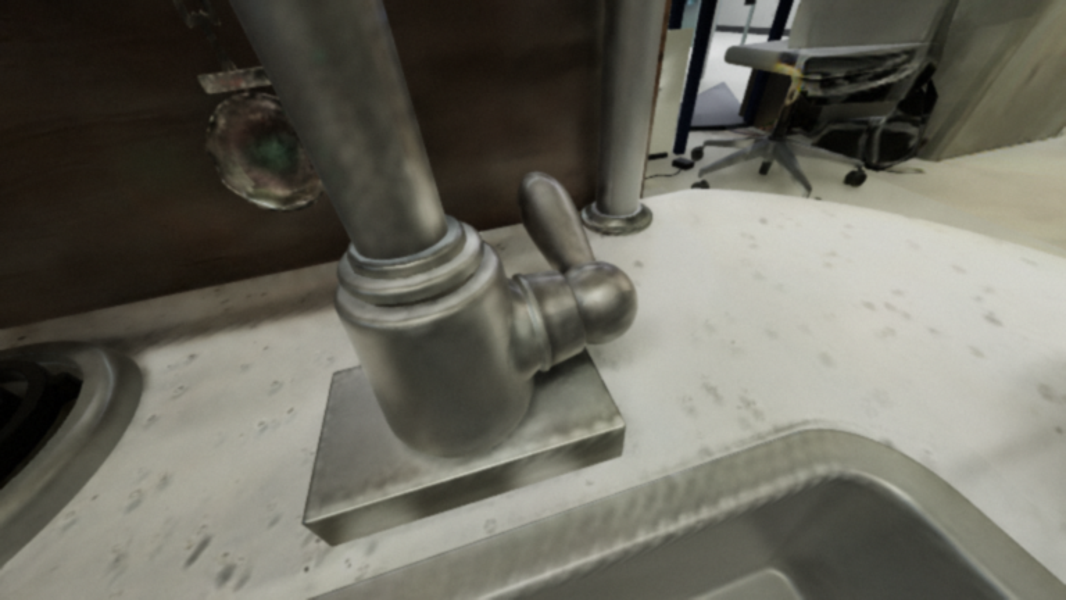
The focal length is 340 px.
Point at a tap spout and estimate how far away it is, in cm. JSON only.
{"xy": [331, 81], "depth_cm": 4.6}
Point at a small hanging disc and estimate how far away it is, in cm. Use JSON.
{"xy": [268, 164], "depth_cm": 12.3}
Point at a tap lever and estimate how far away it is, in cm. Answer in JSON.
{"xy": [575, 307], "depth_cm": 8.9}
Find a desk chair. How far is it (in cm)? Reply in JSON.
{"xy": [861, 59], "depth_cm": 105.8}
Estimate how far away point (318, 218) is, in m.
0.19
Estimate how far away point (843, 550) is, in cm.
11.1
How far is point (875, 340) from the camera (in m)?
0.13
